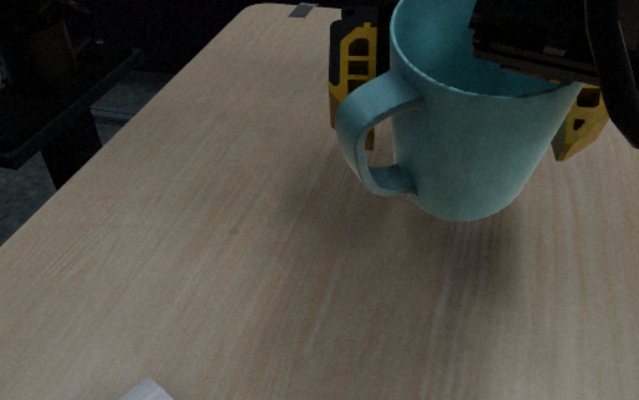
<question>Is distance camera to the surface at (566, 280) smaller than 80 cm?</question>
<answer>yes</answer>
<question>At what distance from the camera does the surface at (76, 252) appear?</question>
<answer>about 36.8 cm</answer>
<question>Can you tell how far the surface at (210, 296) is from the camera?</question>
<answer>about 33.8 cm</answer>
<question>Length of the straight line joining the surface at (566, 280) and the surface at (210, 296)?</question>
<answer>about 21.8 cm</answer>
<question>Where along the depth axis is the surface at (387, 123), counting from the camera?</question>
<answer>about 48.6 cm</answer>
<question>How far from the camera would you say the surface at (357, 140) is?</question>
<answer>about 24.4 cm</answer>
